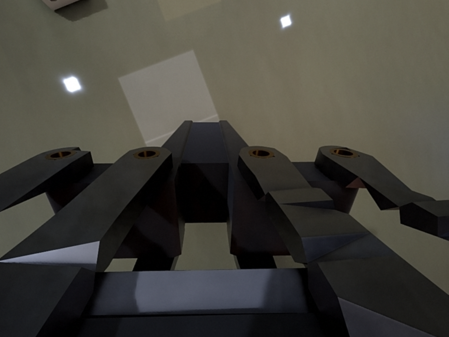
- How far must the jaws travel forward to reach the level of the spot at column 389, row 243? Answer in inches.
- 1.0 in
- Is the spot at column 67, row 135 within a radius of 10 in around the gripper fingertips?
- yep
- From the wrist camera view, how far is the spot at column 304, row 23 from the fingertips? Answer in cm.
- 14.1 cm
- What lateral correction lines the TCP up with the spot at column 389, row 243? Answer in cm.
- right by 16.6 cm
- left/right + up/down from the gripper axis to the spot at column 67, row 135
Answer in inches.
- left by 4.3 in / down by 0.4 in
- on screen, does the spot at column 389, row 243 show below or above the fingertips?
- below
